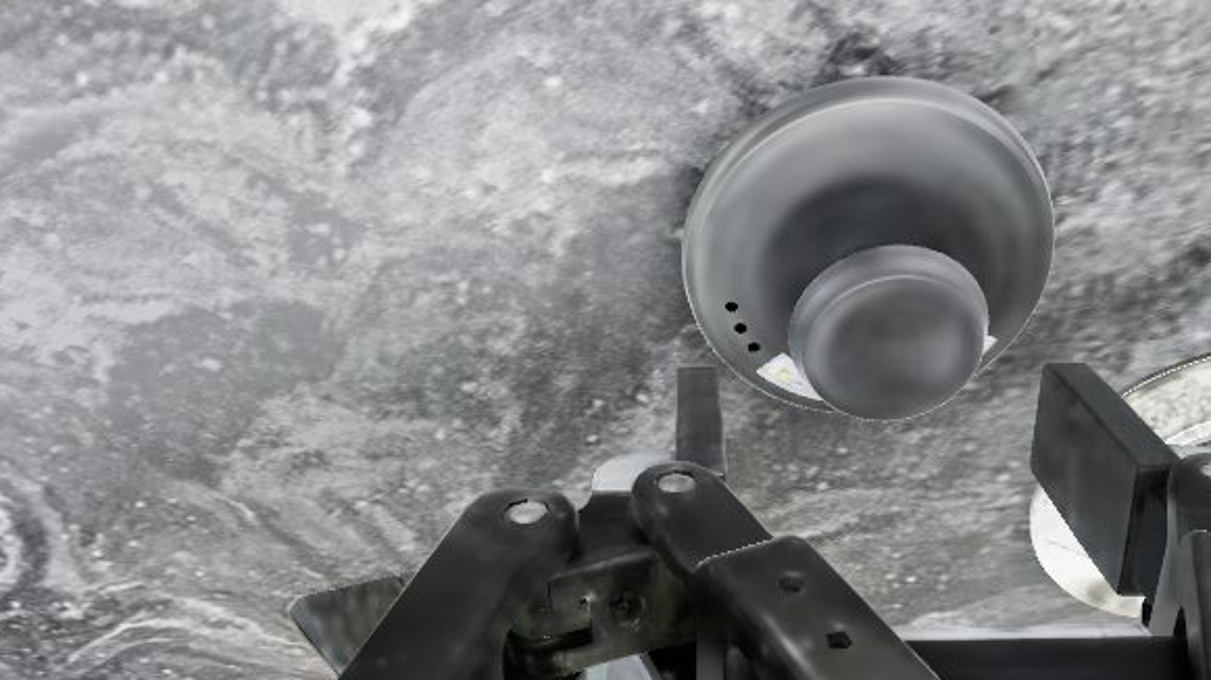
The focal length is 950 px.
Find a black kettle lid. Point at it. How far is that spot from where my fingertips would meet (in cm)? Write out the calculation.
Where the fingertips would meet: at (871, 405), depth ≈ 17.1 cm
Black kettle lid: at (847, 220), depth ≈ 19.5 cm
Ahead = object depth - fingertip depth = 19.5 - 17.1 = 2.4 cm
Right of the fingertips ≈ 0.0 cm
Down from the fingertips ≈ -3.7 cm
Distance = √(ahead² + right² + down²) = √(2.4² + 0.0² + (-3.7)²) = 4.4 cm
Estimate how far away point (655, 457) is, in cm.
13.8
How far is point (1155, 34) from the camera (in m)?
0.193
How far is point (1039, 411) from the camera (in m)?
0.165
